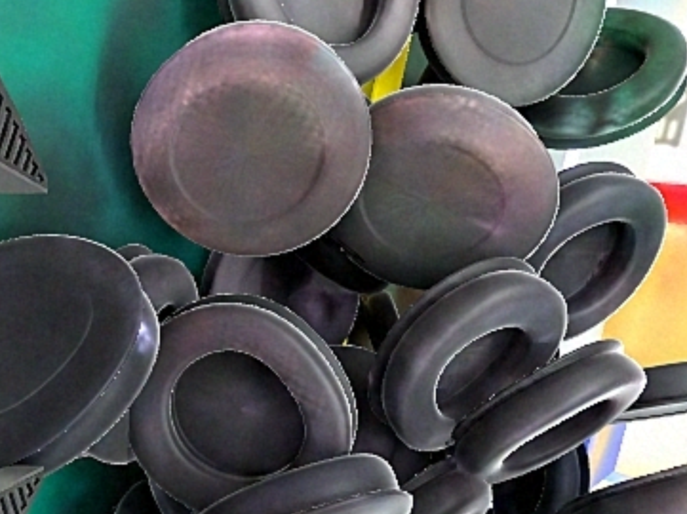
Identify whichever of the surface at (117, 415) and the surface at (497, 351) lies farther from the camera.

It would be the surface at (497, 351).

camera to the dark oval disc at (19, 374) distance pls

I'd say 18.7 centimeters.

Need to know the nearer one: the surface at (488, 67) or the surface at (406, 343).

the surface at (406, 343)

